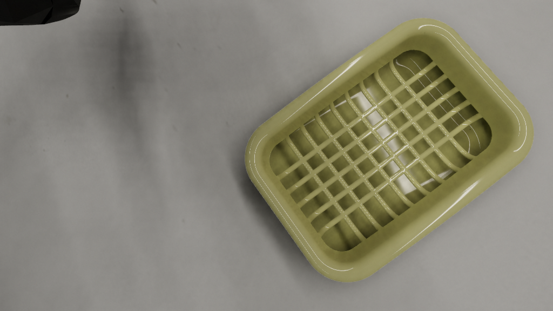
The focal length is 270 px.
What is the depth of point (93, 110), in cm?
17.1
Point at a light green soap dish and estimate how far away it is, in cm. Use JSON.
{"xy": [489, 101], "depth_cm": 12.9}
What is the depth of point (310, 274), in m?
0.152
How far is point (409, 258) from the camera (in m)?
0.150
